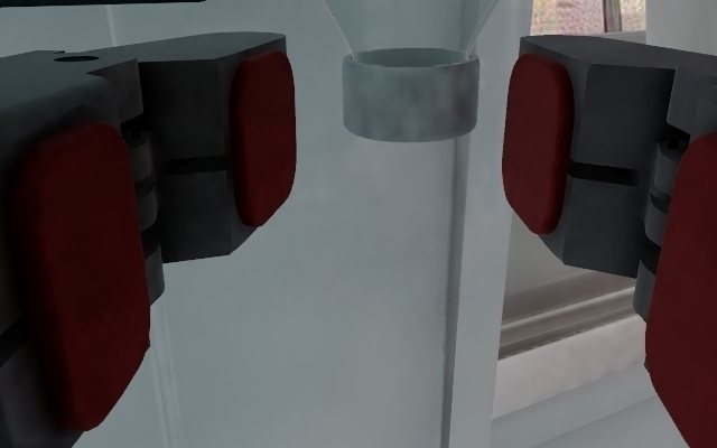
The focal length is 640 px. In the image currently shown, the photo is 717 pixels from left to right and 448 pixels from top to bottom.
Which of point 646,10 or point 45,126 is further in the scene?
point 646,10

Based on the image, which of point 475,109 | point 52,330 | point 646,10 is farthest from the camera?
point 646,10

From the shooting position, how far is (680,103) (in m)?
0.085

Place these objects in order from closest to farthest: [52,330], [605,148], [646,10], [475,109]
[52,330] → [605,148] → [475,109] → [646,10]

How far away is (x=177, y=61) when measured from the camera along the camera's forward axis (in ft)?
0.325

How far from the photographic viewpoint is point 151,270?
99 mm

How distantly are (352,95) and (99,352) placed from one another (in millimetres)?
86

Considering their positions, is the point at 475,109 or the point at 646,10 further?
the point at 646,10

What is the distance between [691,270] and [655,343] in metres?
0.012

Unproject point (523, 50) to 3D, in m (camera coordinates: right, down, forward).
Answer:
(0.033, -0.035, 0.128)

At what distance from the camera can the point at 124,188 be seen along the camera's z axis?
0.238 ft

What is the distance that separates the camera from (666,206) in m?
0.092

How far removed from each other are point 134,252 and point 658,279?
0.061 m

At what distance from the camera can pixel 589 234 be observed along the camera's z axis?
106mm

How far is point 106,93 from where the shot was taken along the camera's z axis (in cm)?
7.2

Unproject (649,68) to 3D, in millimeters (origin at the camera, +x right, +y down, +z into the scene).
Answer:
(43, -23, 94)

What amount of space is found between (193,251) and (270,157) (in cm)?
2.4

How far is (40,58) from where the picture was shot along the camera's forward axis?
0.090 metres

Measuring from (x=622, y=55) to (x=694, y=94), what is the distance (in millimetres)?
28

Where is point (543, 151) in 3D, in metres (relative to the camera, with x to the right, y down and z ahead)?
(0.032, -0.013, 0.111)

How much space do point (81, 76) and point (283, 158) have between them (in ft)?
0.189

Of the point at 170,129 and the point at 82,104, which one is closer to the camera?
the point at 82,104

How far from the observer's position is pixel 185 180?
4.18 inches
